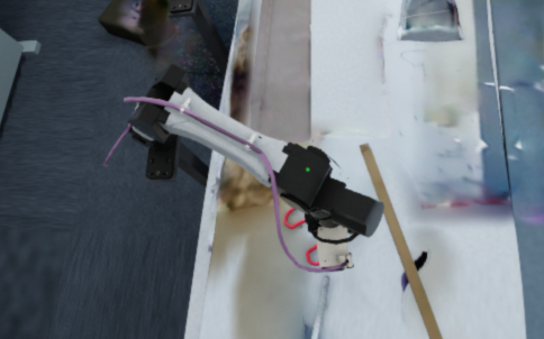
The range from the camera to the grey iron soleplate at pixel (422, 5) is 0.938 m.
The straight-line distance between point (454, 12) and the grey iron soleplate at pixel (422, 5) is 0.079 m.
The image puts point (356, 286) at a depth of 0.753 m.
The range from the camera to point (454, 12) is 0.909 m.
Point (112, 55) sits 2.125 m from the camera.
